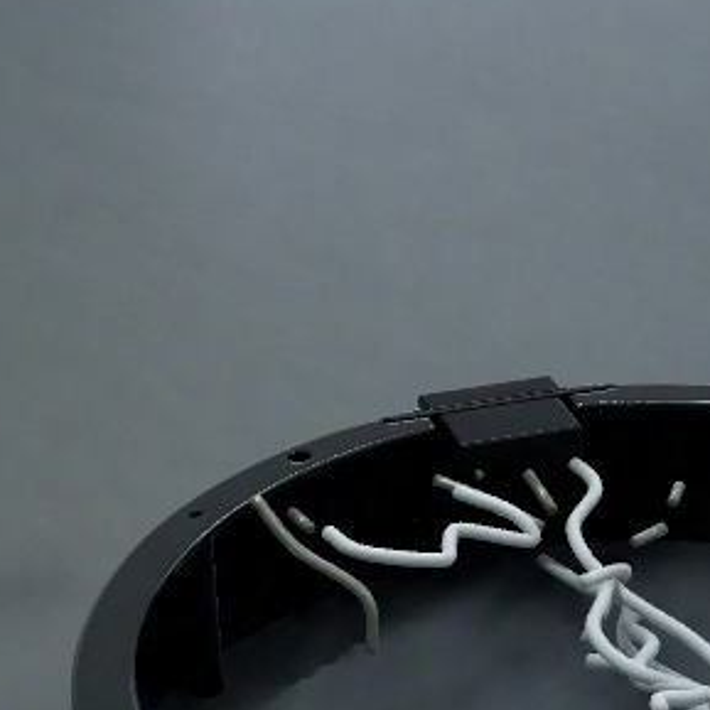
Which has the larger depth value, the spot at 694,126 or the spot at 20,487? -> spot at 694,126
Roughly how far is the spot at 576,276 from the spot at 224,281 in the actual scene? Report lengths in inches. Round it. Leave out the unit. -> 4
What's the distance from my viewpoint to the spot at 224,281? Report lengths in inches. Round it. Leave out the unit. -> 31
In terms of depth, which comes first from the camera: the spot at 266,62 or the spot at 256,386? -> spot at 256,386
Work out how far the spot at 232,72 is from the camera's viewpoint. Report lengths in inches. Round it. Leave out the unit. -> 39
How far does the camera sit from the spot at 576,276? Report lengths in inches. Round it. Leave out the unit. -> 31
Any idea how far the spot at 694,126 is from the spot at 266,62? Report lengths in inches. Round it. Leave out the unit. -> 7
